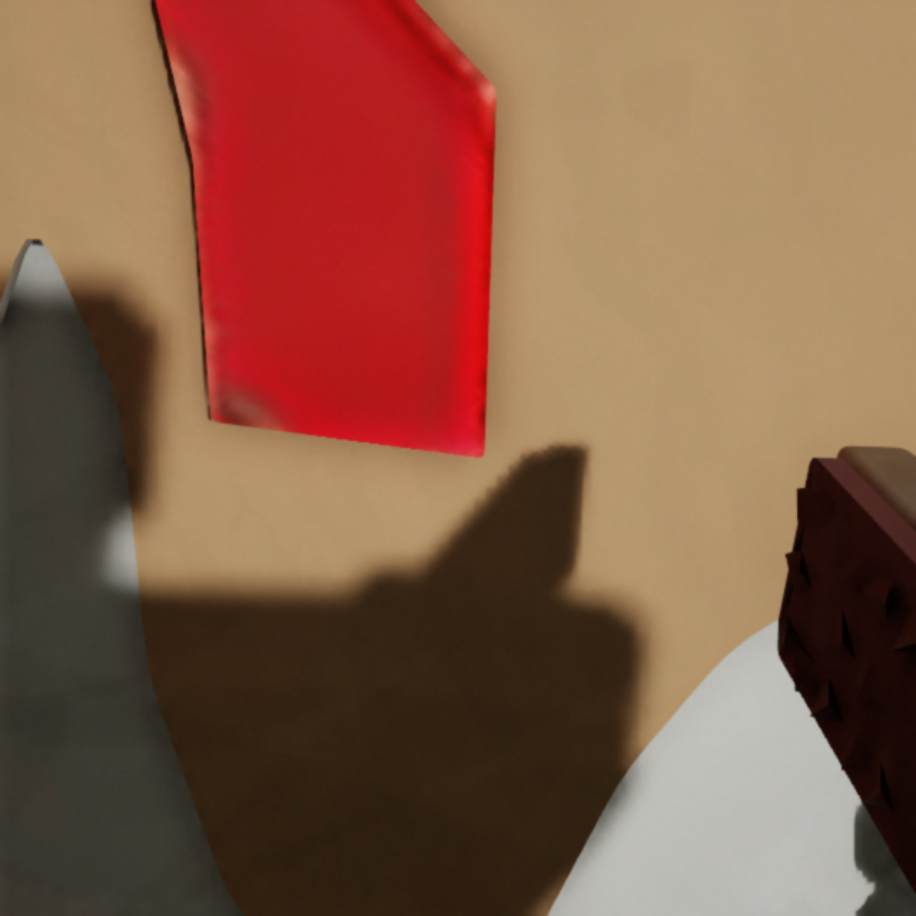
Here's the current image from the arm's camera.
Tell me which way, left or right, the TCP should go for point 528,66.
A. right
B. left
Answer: A
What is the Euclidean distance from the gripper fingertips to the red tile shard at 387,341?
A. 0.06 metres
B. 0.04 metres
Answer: B
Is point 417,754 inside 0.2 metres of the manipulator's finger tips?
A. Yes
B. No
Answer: A
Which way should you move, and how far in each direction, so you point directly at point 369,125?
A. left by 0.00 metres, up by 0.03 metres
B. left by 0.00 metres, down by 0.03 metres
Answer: A
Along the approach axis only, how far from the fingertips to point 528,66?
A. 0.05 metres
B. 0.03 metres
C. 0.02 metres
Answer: A
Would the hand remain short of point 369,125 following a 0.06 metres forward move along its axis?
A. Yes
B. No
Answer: B
